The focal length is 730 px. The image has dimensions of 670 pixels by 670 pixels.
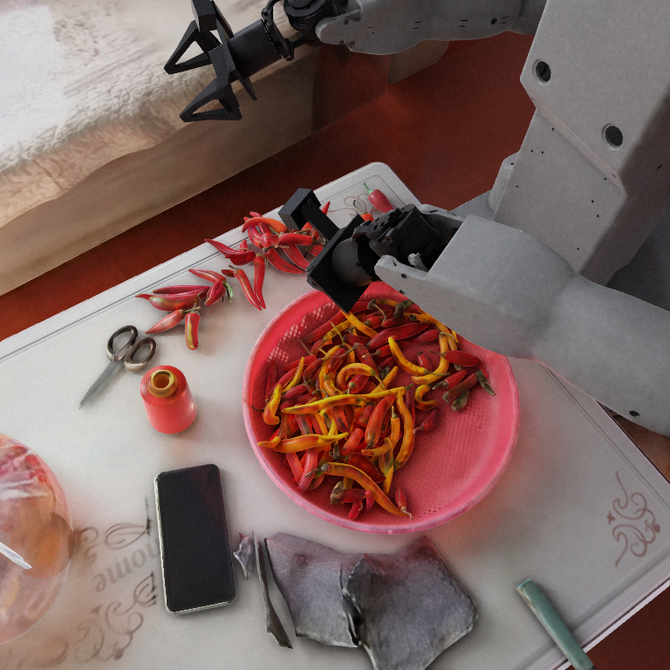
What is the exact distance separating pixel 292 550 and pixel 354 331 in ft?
1.017

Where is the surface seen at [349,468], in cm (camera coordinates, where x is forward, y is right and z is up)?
(90.9, 1.8, -16.7)

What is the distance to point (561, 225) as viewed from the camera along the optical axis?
1063 mm

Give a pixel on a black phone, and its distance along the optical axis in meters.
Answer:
(195,587), 0.856 meters

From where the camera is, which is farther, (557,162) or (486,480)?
(557,162)

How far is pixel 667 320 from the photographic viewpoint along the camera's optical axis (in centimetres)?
64.8

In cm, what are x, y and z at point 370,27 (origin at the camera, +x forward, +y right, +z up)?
(97.1, 4.7, 40.9)

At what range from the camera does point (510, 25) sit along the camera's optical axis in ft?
3.576

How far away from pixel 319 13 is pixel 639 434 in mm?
890

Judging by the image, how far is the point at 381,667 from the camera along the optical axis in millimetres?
823

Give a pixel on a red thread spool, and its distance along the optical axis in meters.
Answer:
(167, 398), 0.881 meters

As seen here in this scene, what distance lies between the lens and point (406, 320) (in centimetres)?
105.2

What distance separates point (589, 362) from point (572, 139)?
39.1 centimetres

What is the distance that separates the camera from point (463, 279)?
68.1 centimetres

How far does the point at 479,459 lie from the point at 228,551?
1.117 ft

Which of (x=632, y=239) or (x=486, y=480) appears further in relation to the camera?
(x=632, y=239)

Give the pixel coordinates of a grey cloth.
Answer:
(367, 594)

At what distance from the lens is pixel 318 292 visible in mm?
1019

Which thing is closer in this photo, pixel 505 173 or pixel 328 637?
pixel 328 637

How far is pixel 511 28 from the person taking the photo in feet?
3.659

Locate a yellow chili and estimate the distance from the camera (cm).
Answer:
(342,378), 98.3 cm
